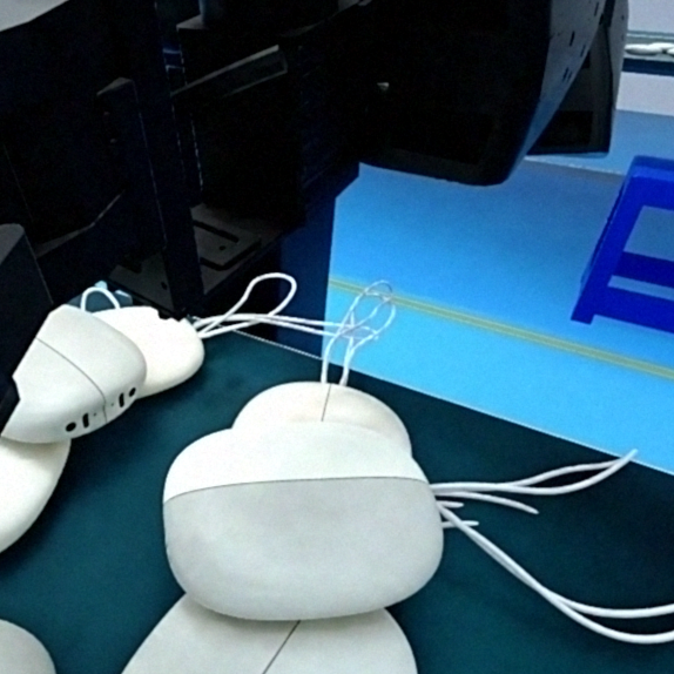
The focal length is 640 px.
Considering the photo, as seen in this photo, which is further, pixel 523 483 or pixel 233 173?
pixel 523 483

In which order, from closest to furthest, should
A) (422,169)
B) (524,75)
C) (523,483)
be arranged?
1. (524,75)
2. (422,169)
3. (523,483)

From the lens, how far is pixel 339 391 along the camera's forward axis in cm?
34.1

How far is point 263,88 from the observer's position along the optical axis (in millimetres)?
179

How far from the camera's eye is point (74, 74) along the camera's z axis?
4.48 inches

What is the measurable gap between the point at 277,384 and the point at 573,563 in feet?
0.58

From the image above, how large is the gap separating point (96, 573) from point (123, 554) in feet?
0.04

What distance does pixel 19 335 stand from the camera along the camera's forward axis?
0.09 meters

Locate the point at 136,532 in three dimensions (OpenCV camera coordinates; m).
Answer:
(-0.089, 0.086, 0.280)

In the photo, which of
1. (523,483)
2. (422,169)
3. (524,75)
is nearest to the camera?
(524,75)

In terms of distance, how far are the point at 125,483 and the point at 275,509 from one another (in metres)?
0.11

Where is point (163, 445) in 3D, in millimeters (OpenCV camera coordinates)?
(-91, 56, 329)

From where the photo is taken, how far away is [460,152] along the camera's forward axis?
225 millimetres

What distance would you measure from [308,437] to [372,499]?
0.04 meters

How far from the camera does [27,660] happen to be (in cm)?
20.5

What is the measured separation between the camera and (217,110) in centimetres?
19.2

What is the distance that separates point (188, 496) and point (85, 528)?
78mm

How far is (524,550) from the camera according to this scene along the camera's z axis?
0.30 m

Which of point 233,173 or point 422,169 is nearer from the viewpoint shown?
point 233,173

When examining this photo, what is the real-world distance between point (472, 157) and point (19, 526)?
0.740ft

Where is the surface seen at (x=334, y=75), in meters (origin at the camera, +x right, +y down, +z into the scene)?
(-0.001, -0.079, 0.191)

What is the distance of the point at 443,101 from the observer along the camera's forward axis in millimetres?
209
